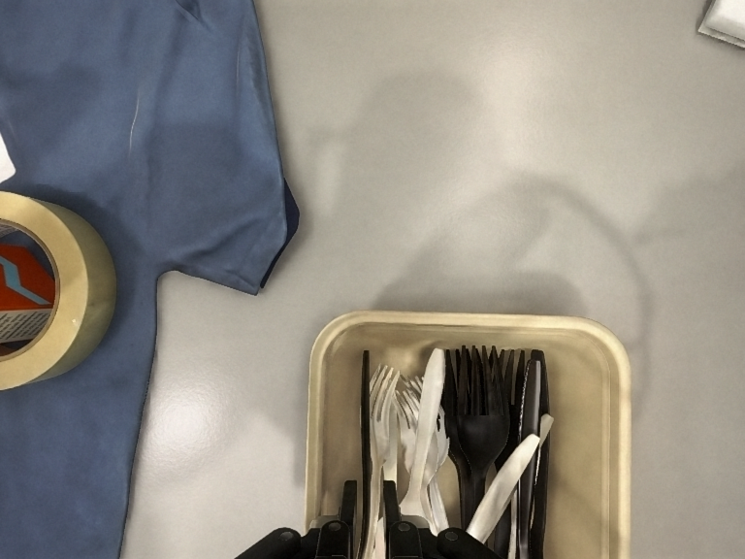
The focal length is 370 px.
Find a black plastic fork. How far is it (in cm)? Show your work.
Position in the image: (484, 448)
Edge pixels: (457, 433), (509, 433)
Size in pixels = 509 - 457 = 52 px
True size ≈ 2.7 cm
Distance from the camera = focal length · true size / size in pixels = 370 · 2.7 / 52 = 19.2 cm
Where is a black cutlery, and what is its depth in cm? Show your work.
Position in the image: (527, 418)
Edge pixels: (528, 435), (533, 360)
Size in pixels = √((533 - 528)² + (435 - 360)²) = 75 px
True size ≈ 4.1 cm
Distance from the camera = focal length · true size / size in pixels = 370 · 4.1 / 75 = 20.2 cm
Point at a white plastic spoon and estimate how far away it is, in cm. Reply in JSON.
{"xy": [429, 421], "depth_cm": 20.0}
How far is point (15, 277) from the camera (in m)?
0.208
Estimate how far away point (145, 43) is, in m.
0.232
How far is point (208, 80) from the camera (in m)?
0.230
